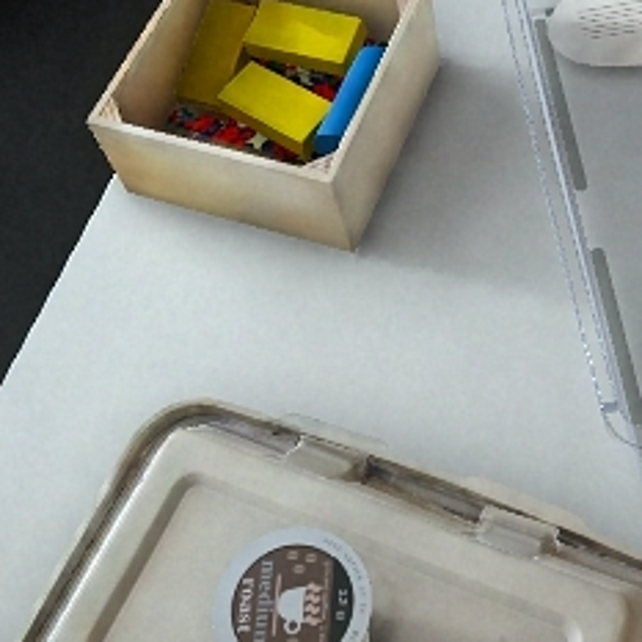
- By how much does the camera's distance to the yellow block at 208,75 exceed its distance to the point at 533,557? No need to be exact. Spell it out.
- nineteen centimetres
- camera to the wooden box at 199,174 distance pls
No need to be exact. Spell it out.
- fifty-nine centimetres
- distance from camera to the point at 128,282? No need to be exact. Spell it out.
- sixty-one centimetres
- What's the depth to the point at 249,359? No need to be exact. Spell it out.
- fifty-eight centimetres
